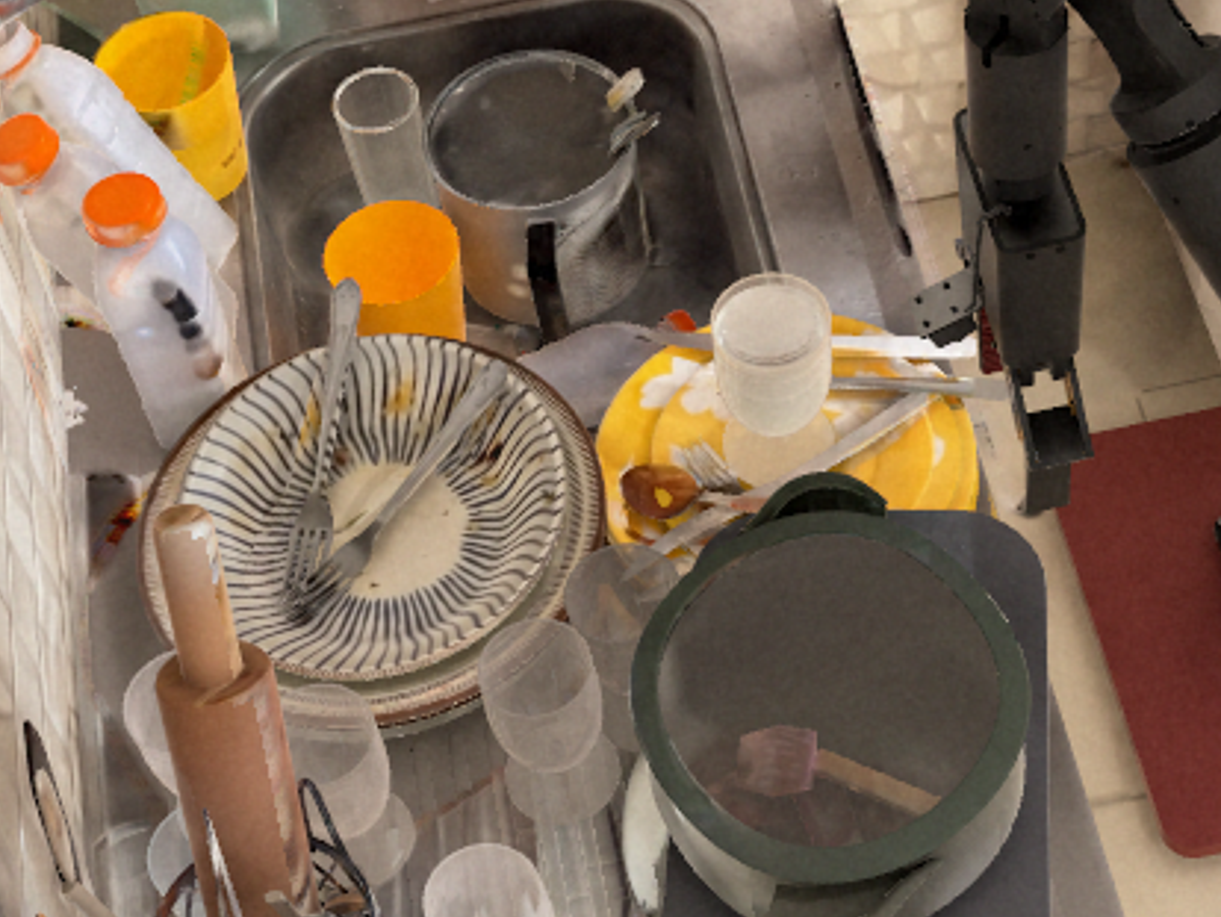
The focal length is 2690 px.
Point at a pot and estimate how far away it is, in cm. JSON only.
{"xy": [785, 735], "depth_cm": 134.5}
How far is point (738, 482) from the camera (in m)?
1.613
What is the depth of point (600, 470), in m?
1.592
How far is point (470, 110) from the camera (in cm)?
184.7
